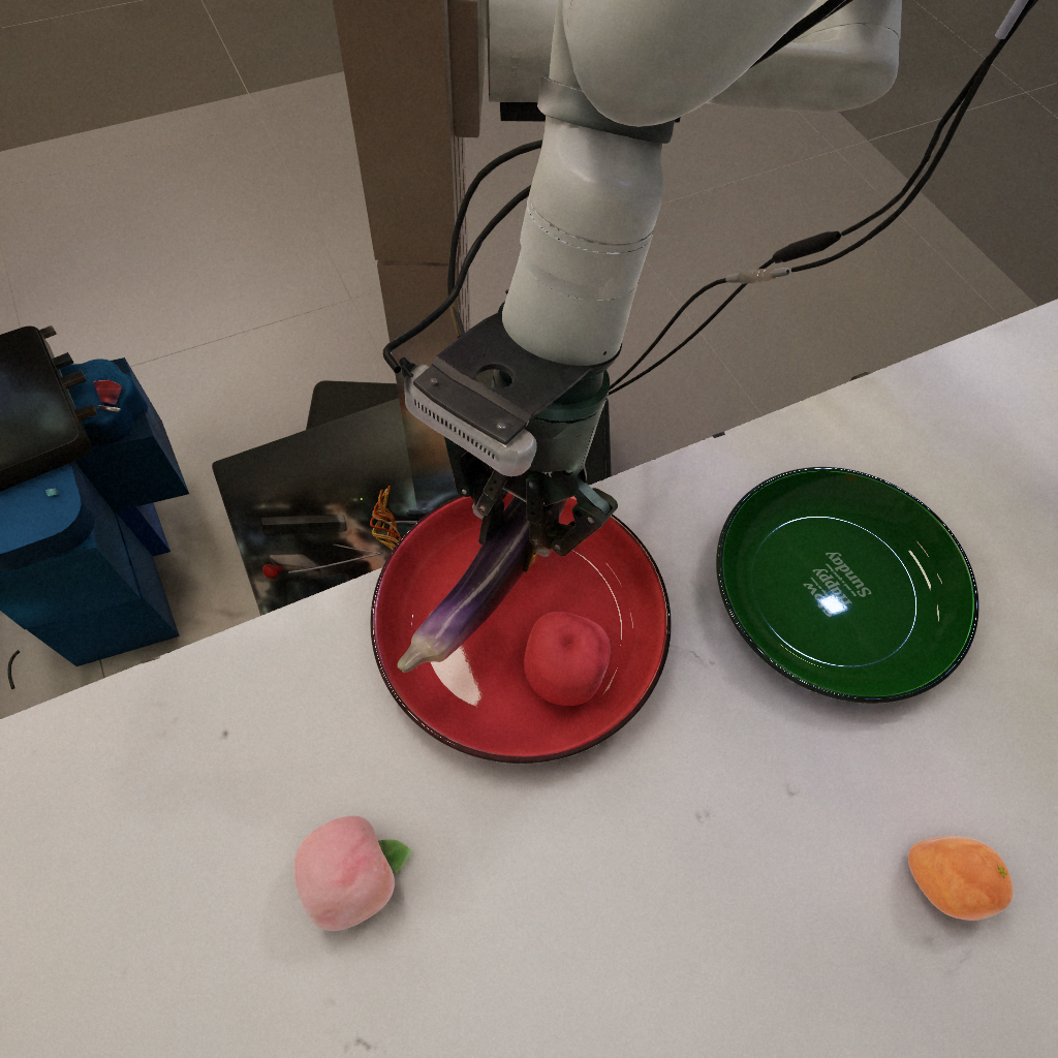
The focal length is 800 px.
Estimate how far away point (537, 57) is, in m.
0.605
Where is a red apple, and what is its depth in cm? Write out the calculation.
Location: (556, 674)
Opposite edges: (551, 702), (580, 615)
Apparent size = sqrt((580 - 551)**2 + (702 - 615)**2) = 92 px
Actual size ~ 7.4 cm
Distance from the camera = focal length * actual size / apparent size = 800 * 7.4 / 92 = 64.3 cm
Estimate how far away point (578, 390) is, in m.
0.488
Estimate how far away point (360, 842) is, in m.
0.542
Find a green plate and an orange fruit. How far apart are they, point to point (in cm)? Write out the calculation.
Green plate: pixel (844, 569), depth ~ 72.0 cm
Orange fruit: pixel (975, 871), depth ~ 54.7 cm
Gap in the image plane ~ 20.0 cm
Depth gap = 72.0 - 54.7 = 17.3 cm
Distance = sqrt(gap in the image plane**2 + depth gap**2) = sqrt(20.0**2 + 17.3**2) = 26.4 cm
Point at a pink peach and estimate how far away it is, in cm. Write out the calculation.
Location: (348, 859)
Opposite edges: (299, 845), (387, 902)
Apparent size = sqrt((387 - 299)**2 + (902 - 845)**2) = 105 px
Actual size ~ 7.2 cm
Distance from the camera = focal length * actual size / apparent size = 800 * 7.2 / 105 = 54.9 cm
